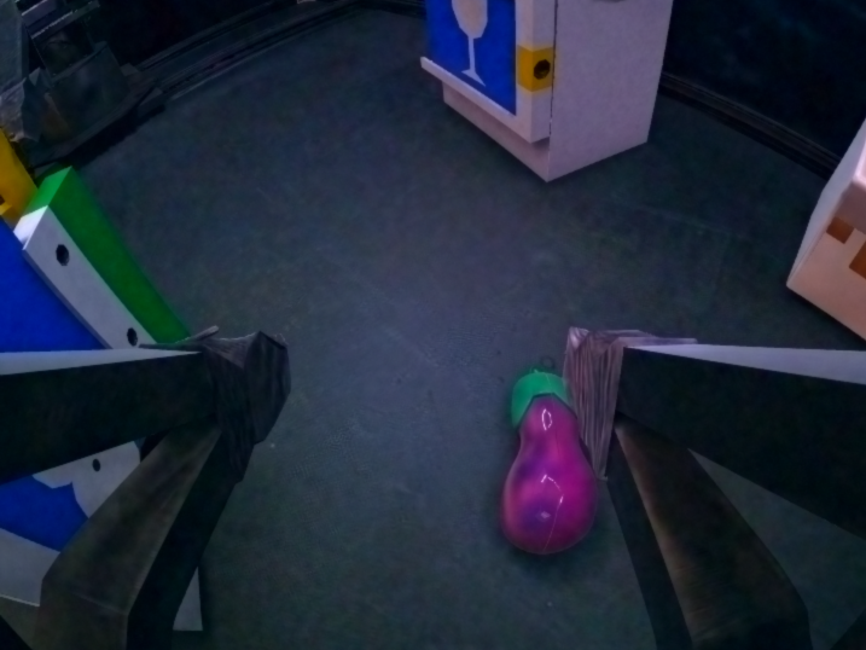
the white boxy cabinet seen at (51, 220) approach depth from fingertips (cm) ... 3.4
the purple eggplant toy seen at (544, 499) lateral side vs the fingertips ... right
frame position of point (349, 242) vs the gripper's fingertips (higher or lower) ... higher
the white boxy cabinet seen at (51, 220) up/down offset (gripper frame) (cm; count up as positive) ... 2.7
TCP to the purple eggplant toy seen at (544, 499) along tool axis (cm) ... 3.6
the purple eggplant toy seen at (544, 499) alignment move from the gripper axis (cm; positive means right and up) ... (3.6, -7.7)
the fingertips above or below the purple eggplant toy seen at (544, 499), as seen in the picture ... above
